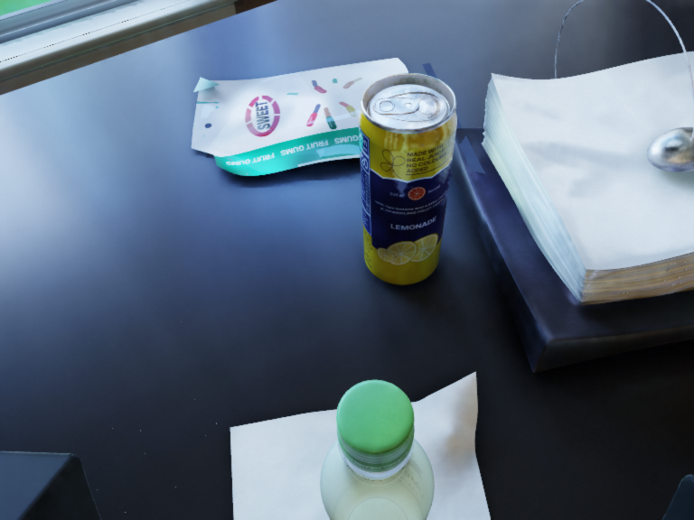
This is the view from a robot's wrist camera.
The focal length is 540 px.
the camera and the spot at pixel (524, 103) more than 250mm apart? Yes or no?
Yes.

What distance separates the black napkin holder near (525, 277) from the camera?
362mm.

How distant is the black napkin holder near (525, 277) from the spot at pixel (123, 322)?
286mm.

In terms of distance to the camera, which is greater: the spot at pixel (216, 111) or the spot at pixel (4, 267)?
The spot at pixel (216, 111).

how far away is the spot at pixel (123, 322) from the camera in this shot
396mm.

How far is the spot at pixel (576, 440) from me, looking through this camera?
327mm.

From where the camera is, is the spot at pixel (262, 11) the more distant one compared to the spot at pixel (73, 248)? Yes or no?
Yes.

